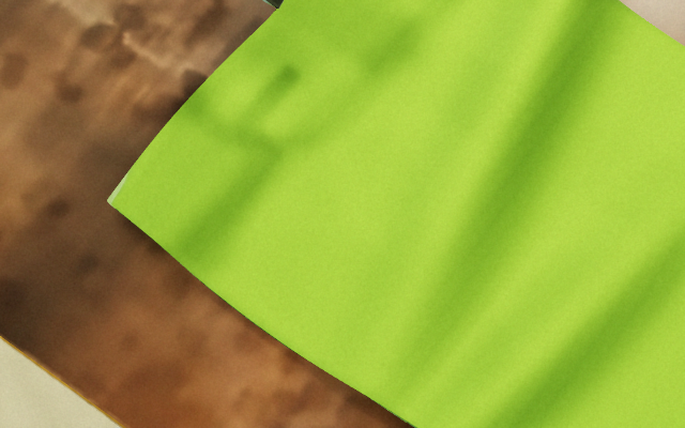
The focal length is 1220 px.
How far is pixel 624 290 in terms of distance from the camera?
1.323ft

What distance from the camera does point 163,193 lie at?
17.02 inches

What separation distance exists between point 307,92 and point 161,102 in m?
0.055

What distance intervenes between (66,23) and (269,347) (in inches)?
6.03

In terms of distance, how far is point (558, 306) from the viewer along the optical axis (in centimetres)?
40.3

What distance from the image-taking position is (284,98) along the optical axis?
442 mm

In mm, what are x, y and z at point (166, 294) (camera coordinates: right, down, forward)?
(-61, 28, 422)

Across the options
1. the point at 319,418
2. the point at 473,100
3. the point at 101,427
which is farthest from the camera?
the point at 101,427

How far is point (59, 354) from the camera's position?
0.418 meters

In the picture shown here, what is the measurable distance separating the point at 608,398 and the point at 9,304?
0.207 m

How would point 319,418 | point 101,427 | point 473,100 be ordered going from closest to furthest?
point 319,418, point 473,100, point 101,427

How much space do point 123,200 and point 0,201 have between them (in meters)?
0.047

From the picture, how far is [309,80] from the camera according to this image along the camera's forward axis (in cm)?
44.4

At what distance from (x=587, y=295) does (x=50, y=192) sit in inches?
7.61

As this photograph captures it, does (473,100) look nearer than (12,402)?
Yes

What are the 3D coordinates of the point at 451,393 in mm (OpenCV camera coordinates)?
(35, 58, 396)

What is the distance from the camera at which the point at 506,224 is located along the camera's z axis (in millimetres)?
417

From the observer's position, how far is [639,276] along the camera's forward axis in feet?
1.328

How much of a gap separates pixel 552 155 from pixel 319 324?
101mm

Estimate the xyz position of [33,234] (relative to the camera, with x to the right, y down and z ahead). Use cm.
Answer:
(-11.0, 0.7, 43.5)

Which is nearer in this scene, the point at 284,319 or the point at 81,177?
the point at 284,319

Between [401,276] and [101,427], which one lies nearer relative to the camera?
[401,276]

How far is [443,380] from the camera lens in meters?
0.398
